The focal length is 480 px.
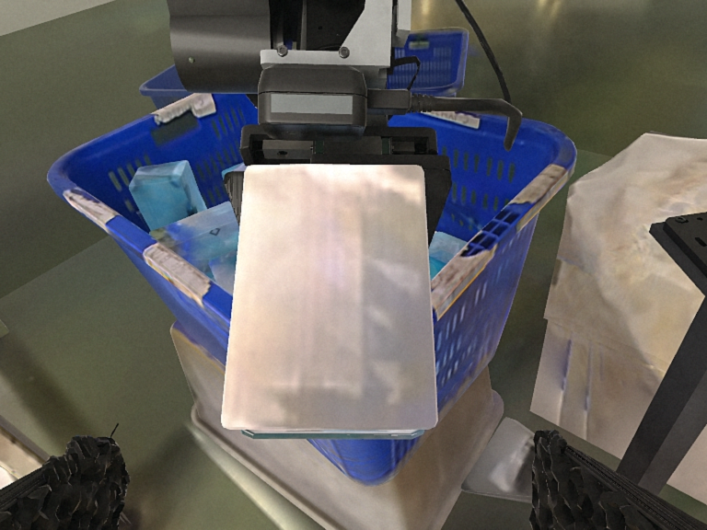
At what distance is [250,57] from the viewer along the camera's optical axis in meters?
0.28

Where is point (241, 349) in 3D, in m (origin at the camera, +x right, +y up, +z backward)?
(-0.033, -0.025, -0.140)

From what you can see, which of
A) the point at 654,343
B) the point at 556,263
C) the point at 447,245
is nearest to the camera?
the point at 447,245

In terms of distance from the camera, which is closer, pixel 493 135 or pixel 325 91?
pixel 325 91

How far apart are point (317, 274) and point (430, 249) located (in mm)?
648

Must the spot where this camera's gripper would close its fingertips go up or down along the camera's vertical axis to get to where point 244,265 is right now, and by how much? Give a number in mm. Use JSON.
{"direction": "up", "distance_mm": 39}

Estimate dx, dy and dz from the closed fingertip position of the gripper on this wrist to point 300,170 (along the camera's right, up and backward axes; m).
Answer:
(-0.013, 0.071, -0.064)

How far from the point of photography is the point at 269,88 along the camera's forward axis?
0.578 feet

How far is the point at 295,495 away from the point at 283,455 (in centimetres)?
14.0

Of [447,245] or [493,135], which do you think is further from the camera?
[447,245]

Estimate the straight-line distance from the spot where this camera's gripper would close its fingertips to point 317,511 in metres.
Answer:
1.08

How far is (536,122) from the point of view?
0.67 m

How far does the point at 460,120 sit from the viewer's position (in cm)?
72.9

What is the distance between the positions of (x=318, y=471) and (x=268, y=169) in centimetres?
88.8

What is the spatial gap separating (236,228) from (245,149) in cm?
54.9

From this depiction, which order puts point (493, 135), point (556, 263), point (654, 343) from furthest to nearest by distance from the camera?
1. point (556, 263)
2. point (654, 343)
3. point (493, 135)

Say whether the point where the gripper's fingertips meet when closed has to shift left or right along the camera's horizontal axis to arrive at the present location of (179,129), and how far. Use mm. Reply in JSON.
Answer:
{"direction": "left", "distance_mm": 328}

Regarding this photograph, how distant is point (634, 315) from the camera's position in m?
0.89

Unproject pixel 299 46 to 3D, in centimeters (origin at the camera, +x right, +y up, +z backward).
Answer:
(-3.2, 13.1, -28.5)

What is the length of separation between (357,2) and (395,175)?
17.3 centimetres

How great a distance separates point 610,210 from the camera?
1.12 metres

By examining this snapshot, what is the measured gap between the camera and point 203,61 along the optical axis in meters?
0.28

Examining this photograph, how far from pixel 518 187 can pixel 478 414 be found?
58.4 centimetres

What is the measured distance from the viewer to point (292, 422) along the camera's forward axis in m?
0.13

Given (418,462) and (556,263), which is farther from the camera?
(556,263)

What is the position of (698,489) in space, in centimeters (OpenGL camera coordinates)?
(69.9, -45.7, -96.6)

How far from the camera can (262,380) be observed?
13.7cm
